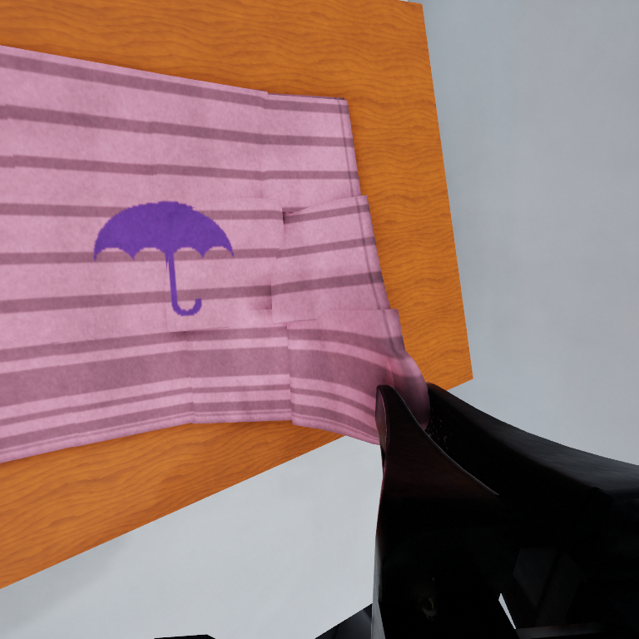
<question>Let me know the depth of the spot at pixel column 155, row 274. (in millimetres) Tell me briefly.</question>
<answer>Estimated at 143 mm.</answer>
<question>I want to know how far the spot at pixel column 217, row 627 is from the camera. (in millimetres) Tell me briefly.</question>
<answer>Roughly 284 mm from the viewpoint.</answer>
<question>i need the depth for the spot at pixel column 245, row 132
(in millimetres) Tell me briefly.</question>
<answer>155 mm or so.</answer>
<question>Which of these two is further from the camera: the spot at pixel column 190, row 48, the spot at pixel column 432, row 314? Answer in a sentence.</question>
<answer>The spot at pixel column 432, row 314 is further.</answer>
